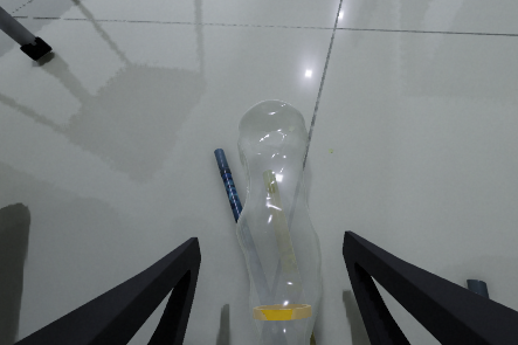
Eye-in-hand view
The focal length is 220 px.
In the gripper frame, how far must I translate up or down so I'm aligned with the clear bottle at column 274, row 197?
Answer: 1.6cm up
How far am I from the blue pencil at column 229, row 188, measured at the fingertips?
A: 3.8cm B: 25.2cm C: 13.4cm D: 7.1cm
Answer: D
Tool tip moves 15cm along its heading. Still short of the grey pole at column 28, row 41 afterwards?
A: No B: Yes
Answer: B
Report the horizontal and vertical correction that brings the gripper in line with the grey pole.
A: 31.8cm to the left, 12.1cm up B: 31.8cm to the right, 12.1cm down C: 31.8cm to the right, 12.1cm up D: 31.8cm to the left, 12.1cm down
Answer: A
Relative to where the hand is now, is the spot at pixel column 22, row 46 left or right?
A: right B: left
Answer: B
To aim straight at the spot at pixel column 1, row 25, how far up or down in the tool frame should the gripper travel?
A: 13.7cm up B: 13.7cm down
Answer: A
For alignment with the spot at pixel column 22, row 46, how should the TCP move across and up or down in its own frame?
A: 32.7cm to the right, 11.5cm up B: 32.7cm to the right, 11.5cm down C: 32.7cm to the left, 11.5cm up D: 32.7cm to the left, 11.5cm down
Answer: C
